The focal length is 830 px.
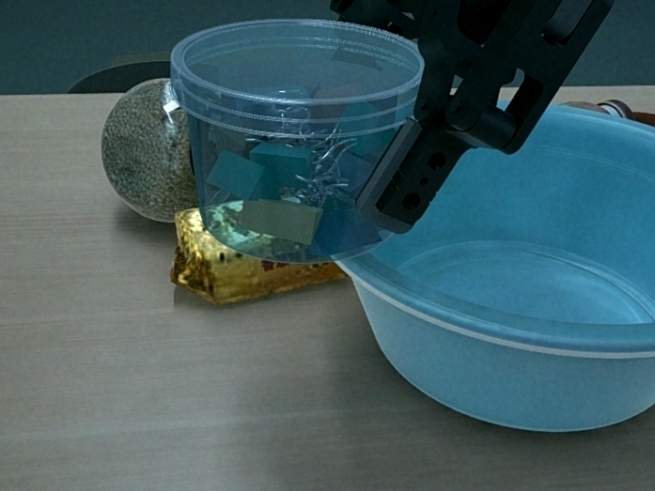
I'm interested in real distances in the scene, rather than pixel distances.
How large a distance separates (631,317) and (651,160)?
0.287ft

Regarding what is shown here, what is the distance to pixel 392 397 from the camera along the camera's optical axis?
38.6 centimetres

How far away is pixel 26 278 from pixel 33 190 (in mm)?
103

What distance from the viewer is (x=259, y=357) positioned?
16.11 inches

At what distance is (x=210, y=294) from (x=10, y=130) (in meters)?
0.275

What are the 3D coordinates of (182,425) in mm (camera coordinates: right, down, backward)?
(-63, 78, -369)

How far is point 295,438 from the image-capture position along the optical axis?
0.363m

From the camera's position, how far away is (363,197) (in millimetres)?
283

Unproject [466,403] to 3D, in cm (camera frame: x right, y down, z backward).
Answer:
(6.0, 6.9, -36.0)

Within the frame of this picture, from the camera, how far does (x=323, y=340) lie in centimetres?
42.1

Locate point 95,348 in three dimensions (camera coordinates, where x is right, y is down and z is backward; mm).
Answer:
(-112, 50, -413)

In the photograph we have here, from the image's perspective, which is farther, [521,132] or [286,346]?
[286,346]

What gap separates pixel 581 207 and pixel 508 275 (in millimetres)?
59

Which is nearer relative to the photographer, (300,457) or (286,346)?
(300,457)

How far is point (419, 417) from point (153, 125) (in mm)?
219

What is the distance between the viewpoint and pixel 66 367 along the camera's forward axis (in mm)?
401

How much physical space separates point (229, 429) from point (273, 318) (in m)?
0.081

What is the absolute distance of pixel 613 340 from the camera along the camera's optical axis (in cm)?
29.0

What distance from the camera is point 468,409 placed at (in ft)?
1.193

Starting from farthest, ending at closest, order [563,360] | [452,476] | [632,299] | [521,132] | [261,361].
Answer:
[632,299] → [261,361] → [452,476] → [563,360] → [521,132]

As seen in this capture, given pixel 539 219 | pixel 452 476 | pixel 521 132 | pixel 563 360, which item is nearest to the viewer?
pixel 521 132

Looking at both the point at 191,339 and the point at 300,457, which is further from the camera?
the point at 191,339

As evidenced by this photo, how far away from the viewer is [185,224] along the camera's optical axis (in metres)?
0.453
